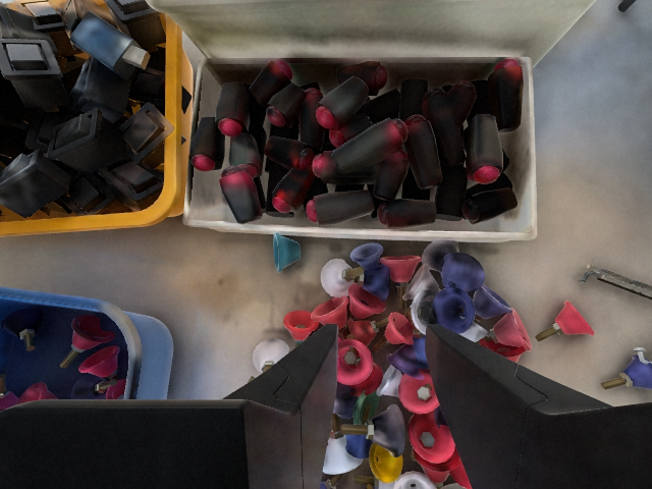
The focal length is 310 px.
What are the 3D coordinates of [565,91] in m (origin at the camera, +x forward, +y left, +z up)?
(0.204, -0.166, 0.106)

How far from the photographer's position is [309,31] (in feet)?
0.563

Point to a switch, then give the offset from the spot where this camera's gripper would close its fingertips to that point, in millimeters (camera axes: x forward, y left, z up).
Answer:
(40, 89), offset (68, 165, 112)

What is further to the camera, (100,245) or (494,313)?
(100,245)

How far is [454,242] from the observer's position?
0.194 metres

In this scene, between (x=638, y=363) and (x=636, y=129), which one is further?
(x=636, y=129)

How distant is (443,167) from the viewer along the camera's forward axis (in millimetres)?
181

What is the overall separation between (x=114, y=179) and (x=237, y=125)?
0.248 feet

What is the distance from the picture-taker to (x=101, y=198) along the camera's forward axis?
195 millimetres

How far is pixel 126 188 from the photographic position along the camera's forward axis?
18.5cm

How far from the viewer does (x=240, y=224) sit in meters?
0.179

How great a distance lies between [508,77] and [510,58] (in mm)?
13

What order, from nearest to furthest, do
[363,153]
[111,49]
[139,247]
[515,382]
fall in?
[515,382] < [363,153] < [111,49] < [139,247]

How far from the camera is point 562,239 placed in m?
0.193

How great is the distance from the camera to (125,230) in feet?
0.770

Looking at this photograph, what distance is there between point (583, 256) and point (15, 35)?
0.354 metres

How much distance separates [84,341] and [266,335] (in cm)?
11.2

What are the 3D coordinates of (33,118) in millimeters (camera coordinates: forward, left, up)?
(191, 164, 71)
